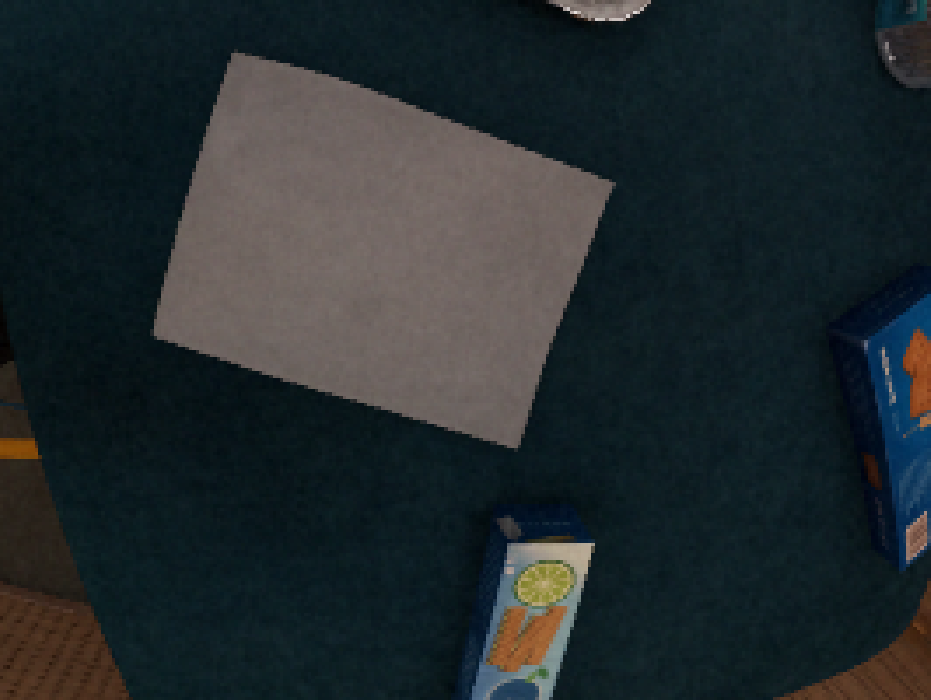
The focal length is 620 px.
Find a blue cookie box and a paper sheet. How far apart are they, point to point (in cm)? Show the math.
Blue cookie box: pixel (516, 558), depth ≈ 30.9 cm
Paper sheet: pixel (397, 246), depth ≈ 31.8 cm
Difference across the image ≈ 17.7 cm
Depth difference = 31.8 - 30.9 = 0.9 cm
Total distance = √(difference across the image² + depth difference²) = √(17.7² + 0.9²) = 17.7 cm
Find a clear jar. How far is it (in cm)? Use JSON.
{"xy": [918, 64], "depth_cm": 26.6}
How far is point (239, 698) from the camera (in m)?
0.385
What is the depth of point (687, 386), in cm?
33.9
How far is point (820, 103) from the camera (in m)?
0.304
